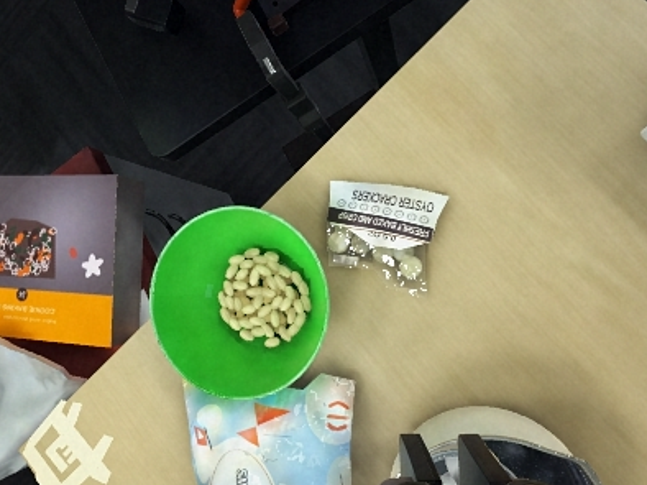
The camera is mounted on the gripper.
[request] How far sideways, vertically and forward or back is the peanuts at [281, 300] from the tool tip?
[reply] 85mm left / 28mm up / 256mm forward
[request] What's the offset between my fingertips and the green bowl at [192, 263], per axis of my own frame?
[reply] 167mm left / 60mm up / 256mm forward
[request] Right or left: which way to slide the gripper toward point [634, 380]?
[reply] Right
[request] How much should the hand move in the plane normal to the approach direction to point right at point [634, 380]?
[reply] 201mm right / 31mm down
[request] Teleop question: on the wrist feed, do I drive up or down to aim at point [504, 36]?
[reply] Up
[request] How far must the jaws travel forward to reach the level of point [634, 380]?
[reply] 218mm
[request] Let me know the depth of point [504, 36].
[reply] 386mm
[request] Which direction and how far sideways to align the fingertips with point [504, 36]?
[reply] 106mm right
